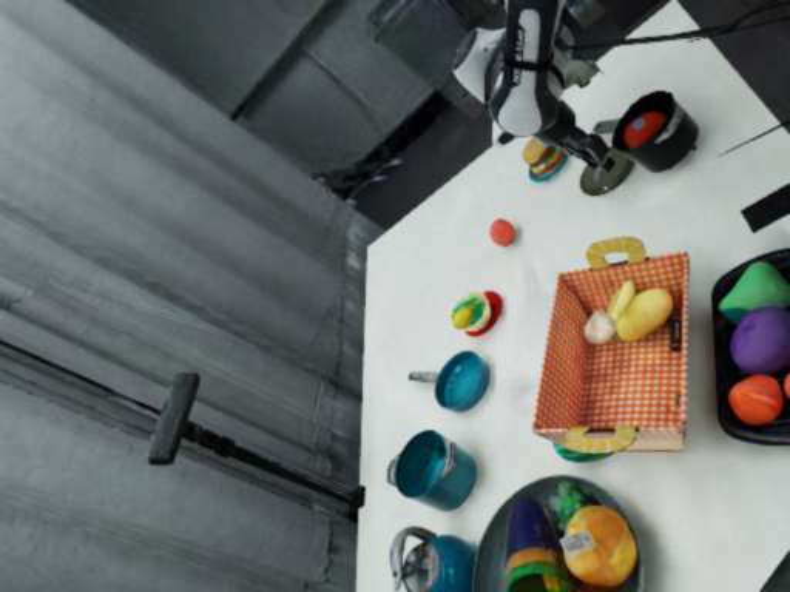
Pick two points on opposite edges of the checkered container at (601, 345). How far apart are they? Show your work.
Real size ≈ 18.0 cm
Edges: (544, 345), (687, 347)
Apparent size = sqrt((687 - 544)^2 + (347 - 345)^2) = 143 px
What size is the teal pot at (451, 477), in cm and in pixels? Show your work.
Real size ≈ 13.4 cm
Edges: (401, 452), (470, 493)
Apparent size = sqrt((470 - 401)^2 + (493 - 452)^2) = 80 px
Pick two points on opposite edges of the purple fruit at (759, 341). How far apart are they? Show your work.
Real size ≈ 7.8 cm
Edges: (759, 307), (759, 374)
Apparent size = 374 - 307 = 67 px
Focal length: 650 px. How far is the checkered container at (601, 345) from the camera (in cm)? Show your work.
Distance = focal length * real size / apparent size = 650 * 18.0 / 143 = 81.8 cm
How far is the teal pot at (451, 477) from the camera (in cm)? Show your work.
Distance = focal length * real size / apparent size = 650 * 13.4 / 80 = 108.9 cm
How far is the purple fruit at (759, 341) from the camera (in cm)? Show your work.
Distance = focal length * real size / apparent size = 650 * 7.8 / 67 = 75.7 cm
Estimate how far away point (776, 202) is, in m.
0.887
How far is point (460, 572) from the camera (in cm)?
90.2
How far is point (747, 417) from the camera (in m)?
0.731
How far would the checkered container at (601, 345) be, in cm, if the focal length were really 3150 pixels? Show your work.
Distance = focal length * real size / apparent size = 3150 * 18.0 / 143 = 396.5 cm
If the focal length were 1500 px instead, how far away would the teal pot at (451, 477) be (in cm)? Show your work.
Distance = focal length * real size / apparent size = 1500 * 13.4 / 80 = 251.2 cm
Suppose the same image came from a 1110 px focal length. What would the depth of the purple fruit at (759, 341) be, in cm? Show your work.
Distance = focal length * real size / apparent size = 1110 * 7.8 / 67 = 129.2 cm
